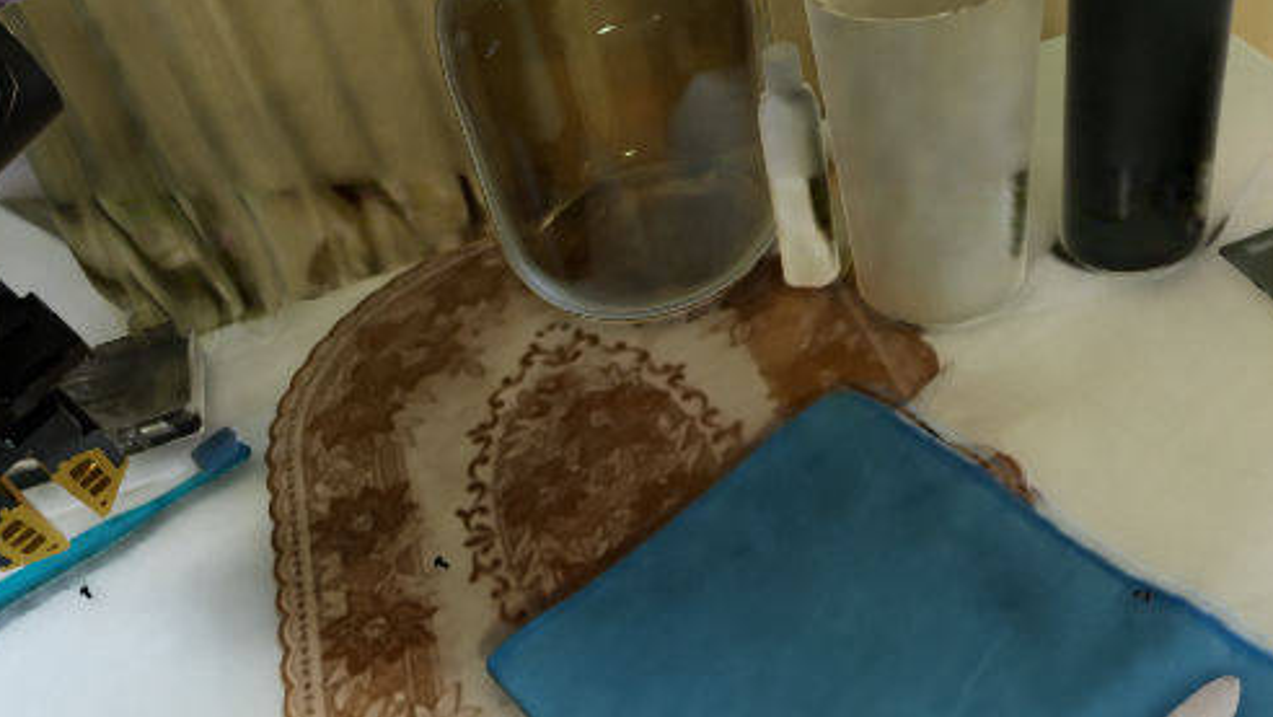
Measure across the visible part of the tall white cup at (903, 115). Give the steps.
Physical size ≈ 7.9 cm
Edges: (826, 115), (1034, 115)
Size in pixels = 1034 - 826 = 208 px
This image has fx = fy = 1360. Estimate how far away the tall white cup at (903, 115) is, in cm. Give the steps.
Depth = focal length * physical size / size in pixels = 1360 * 7.9 / 208 = 51.7 cm
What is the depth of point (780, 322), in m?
0.612
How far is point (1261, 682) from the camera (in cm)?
42.9
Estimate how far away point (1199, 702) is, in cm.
42.2
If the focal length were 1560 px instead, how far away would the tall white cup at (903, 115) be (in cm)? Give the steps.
Depth = focal length * physical size / size in pixels = 1560 * 7.9 / 208 = 59.2 cm
